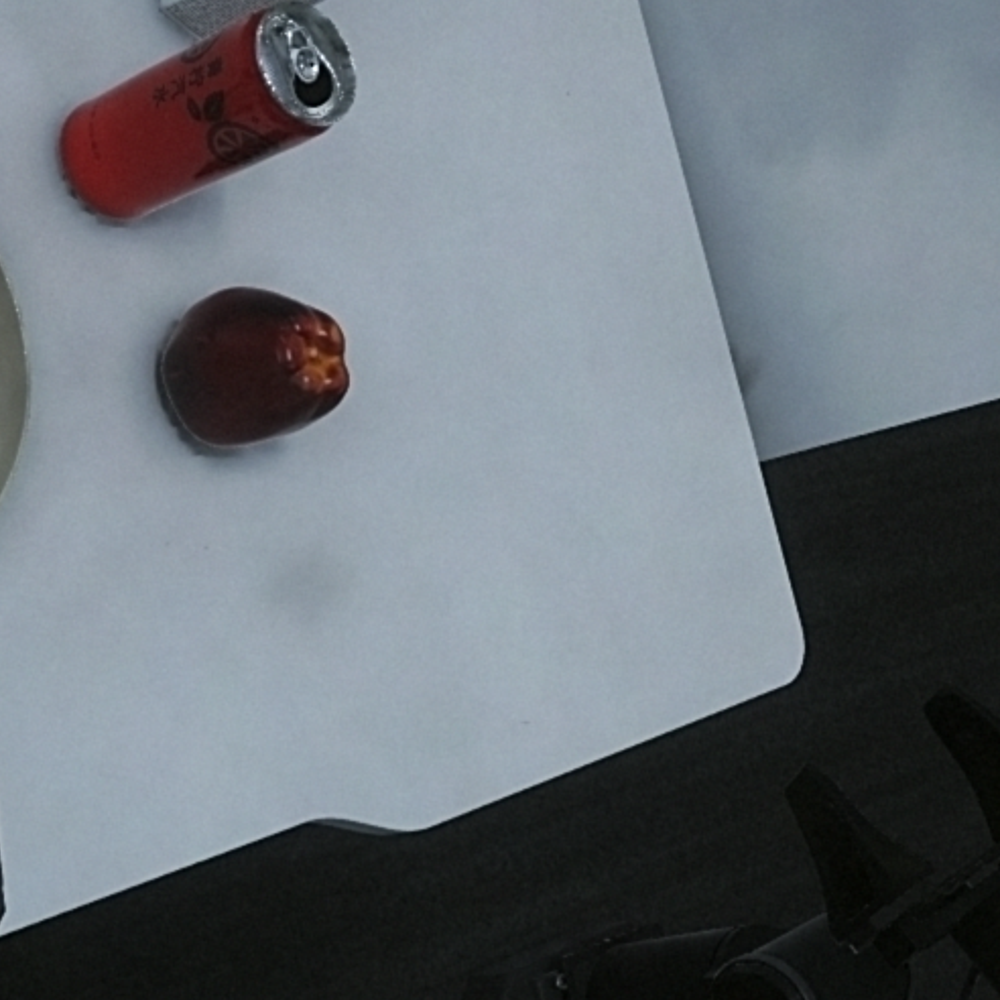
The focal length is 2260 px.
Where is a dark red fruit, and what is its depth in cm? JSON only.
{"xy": [255, 346], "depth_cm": 101.2}
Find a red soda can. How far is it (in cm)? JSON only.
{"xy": [299, 55], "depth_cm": 95.6}
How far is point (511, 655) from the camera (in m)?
1.198
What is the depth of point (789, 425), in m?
1.424
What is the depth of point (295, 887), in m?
2.021
